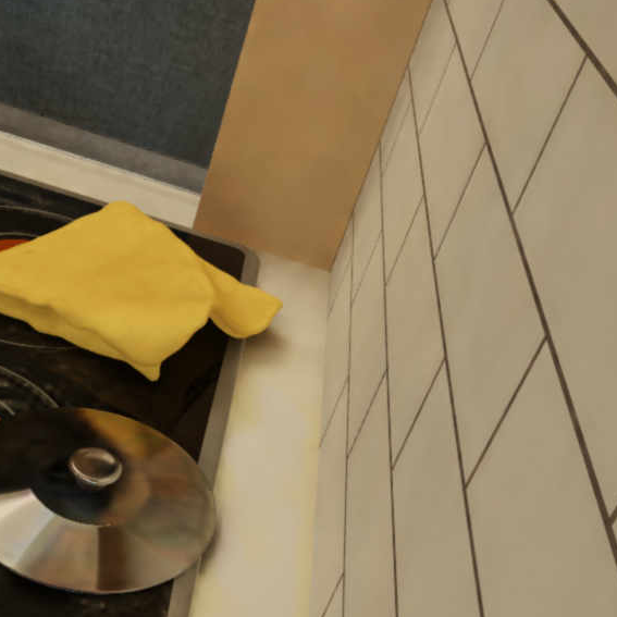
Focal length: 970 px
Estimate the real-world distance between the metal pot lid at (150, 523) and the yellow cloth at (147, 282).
0.119 m

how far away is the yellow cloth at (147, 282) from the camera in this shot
0.387 m

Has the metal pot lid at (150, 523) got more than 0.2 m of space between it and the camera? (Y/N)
Y

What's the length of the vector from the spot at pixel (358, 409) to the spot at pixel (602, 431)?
0.182 m

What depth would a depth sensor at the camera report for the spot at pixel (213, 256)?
0.464 m

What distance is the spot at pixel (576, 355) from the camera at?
0.155 m

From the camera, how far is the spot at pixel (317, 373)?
0.413 m

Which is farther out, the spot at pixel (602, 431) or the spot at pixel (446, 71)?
The spot at pixel (446, 71)

